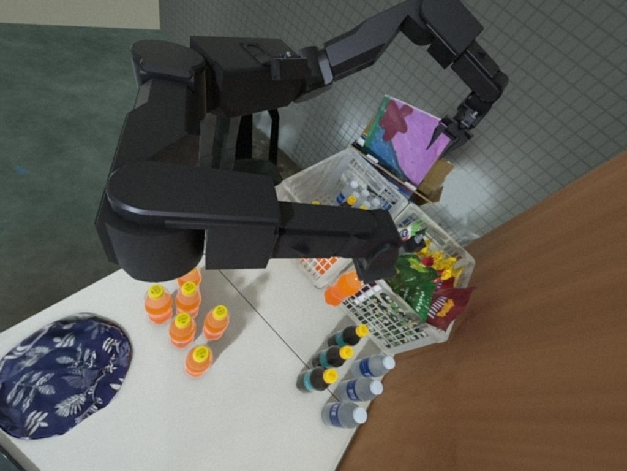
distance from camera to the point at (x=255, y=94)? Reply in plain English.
61.1 centimeters or so.
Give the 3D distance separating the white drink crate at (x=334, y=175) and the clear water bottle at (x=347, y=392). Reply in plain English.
They're about 78.5 centimeters apart.
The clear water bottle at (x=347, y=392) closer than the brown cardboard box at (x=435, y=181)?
yes
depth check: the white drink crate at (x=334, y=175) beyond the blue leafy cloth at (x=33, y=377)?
yes
